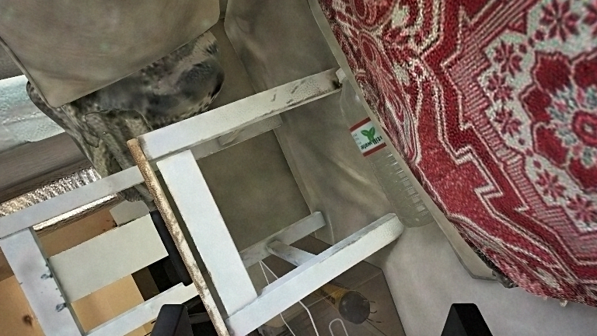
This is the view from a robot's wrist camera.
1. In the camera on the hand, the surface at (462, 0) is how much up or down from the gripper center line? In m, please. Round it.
The TCP, moving up or down in the tool frame to center on the surface at (462, 0), needs to go 0.09 metres up.
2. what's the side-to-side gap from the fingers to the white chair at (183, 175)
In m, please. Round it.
The left-right offset of the white chair at (183, 175) with respect to the end effector is 0.14 metres left.
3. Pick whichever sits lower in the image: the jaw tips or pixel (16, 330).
Pixel (16, 330) is lower in the image.
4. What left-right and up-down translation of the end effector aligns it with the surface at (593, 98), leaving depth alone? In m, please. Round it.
Lining the jaws up with the surface at (593, 98) requires a translation of 0.11 metres right and 0.06 metres up.
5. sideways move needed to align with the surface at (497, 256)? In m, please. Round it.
Lining my fingers up with the surface at (497, 256) takes a sideways move of 0.12 metres right.
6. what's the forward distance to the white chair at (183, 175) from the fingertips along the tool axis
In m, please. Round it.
Along where the gripper points, the separation between its tips and the white chair at (183, 175) is 0.26 metres.
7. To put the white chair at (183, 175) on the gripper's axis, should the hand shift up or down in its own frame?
For pointing at the white chair at (183, 175), the required vertical shift in the tool frame is down.
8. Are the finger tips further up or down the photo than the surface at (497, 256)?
In the photo, the finger tips appear further down.
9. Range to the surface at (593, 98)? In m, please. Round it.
Relative to the camera, the surface at (593, 98) sits at a depth of 0.13 metres.
